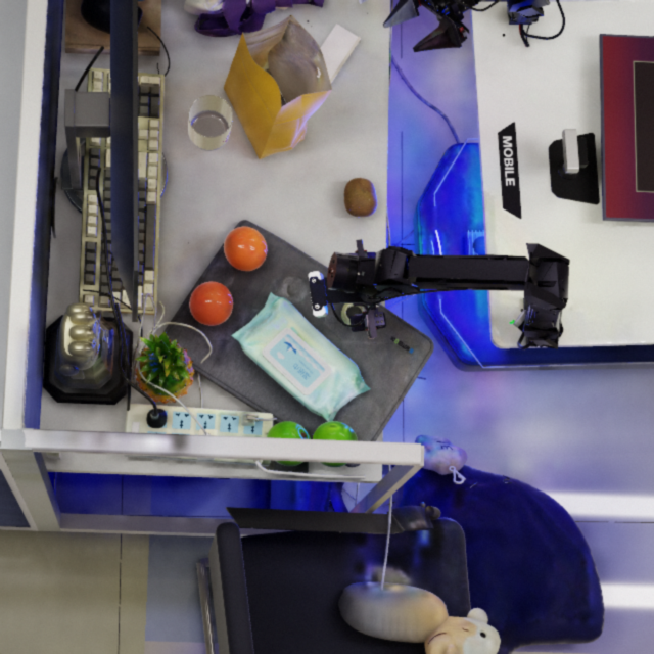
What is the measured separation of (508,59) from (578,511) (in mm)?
1100

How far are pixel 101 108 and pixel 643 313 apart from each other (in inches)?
41.89

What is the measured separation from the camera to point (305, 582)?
3564mm

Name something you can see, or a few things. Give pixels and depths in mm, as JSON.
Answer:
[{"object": "black monitor", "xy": [112, 122], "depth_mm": 2965}, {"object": "light blue wipes pack", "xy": [332, 380], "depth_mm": 3282}, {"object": "yellow paper bag", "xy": [279, 129], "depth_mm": 3258}]

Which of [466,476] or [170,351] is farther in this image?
[466,476]

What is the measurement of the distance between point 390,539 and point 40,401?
2.467 feet

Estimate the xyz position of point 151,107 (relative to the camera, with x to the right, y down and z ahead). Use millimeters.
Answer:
(-313, -391, 3375)

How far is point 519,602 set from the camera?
390.9cm

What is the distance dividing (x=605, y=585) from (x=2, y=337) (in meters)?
1.498

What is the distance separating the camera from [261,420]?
10.772 feet

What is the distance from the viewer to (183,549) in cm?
400.2

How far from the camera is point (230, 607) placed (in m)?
3.071

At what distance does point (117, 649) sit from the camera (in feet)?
12.944

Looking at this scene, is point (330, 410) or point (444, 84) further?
point (444, 84)

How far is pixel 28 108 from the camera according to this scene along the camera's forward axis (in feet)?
9.609

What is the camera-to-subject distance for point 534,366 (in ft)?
13.157

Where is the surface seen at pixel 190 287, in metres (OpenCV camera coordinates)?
(-0.242, -0.070, 3.358)

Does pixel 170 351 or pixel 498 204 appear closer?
pixel 170 351
